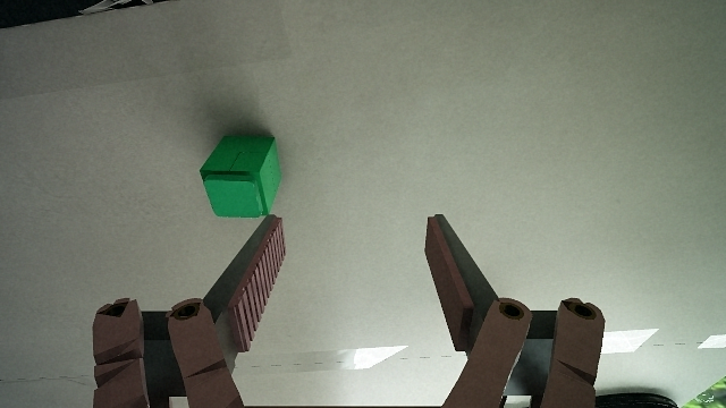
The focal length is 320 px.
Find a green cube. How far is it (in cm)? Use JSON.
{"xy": [250, 176], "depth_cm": 16.9}
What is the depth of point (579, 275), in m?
0.28
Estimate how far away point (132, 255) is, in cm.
27.0
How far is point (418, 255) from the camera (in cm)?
26.8
